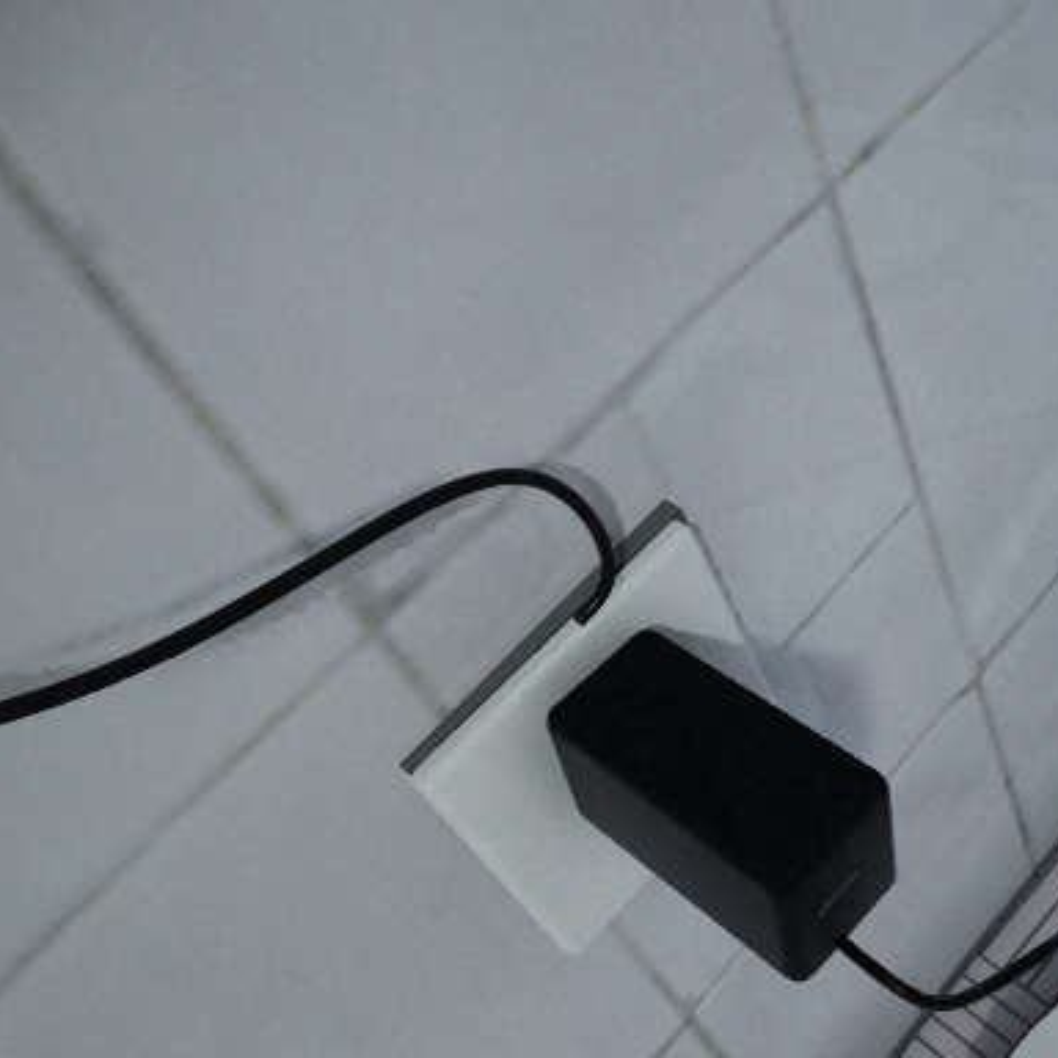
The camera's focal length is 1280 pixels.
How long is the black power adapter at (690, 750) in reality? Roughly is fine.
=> ~8cm
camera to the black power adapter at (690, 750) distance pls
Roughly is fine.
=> ~26cm
